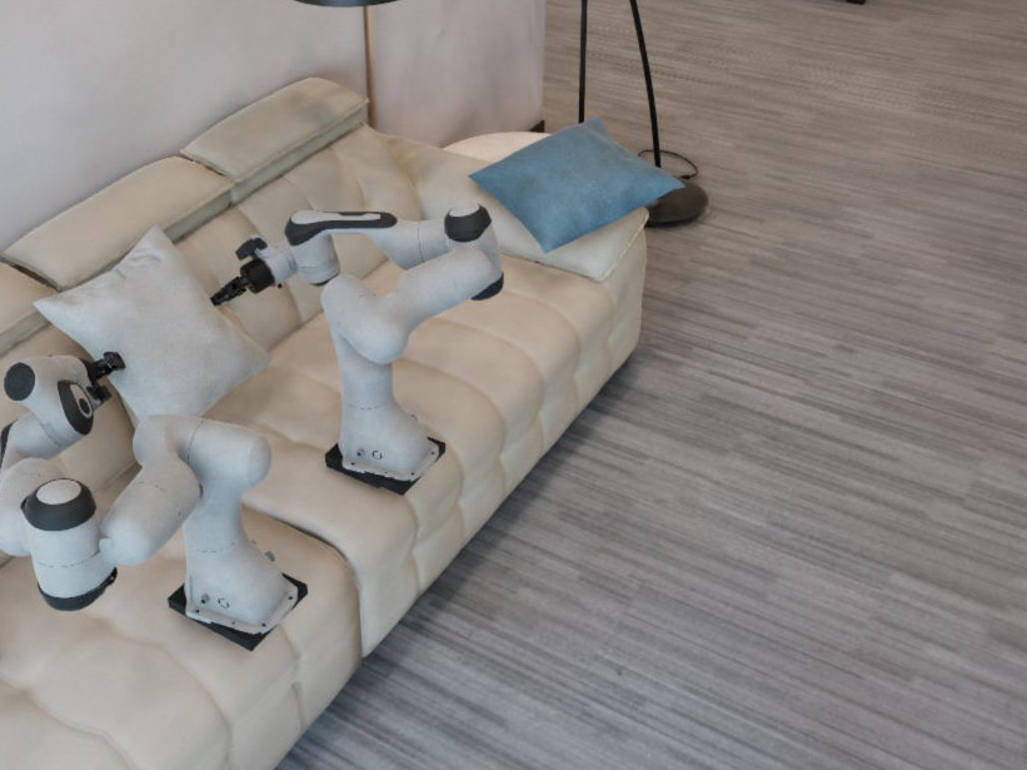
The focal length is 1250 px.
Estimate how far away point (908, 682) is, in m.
2.689
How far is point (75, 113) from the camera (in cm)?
294.1
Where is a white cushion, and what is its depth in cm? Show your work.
Pixel: (173, 323)
Edge pixels: (103, 274), (214, 402)
Size in pixels = √((214 − 103)² + (402 − 274)²) = 169 px
Actual size ≈ 36.8 cm
Distance = focal length × actual size / size in pixels = 1250 × 36.8 / 169 = 272.2 cm
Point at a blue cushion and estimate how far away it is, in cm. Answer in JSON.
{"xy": [569, 174], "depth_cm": 334.6}
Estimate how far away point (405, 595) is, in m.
2.776
